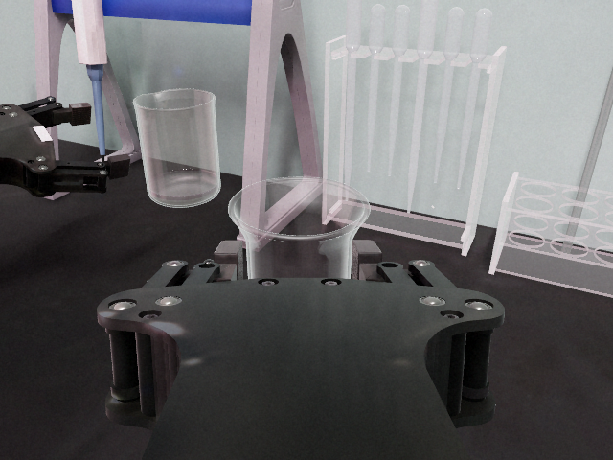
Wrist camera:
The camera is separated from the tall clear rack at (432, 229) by fifty-six centimetres.
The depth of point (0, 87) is eighty-six centimetres.
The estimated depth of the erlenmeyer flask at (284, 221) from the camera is nineteen centimetres.
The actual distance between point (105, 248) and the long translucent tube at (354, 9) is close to thirty-three centimetres.
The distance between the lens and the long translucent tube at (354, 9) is forty-nine centimetres.
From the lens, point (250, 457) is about seven centimetres away.
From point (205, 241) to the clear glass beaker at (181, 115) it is fourteen centimetres.
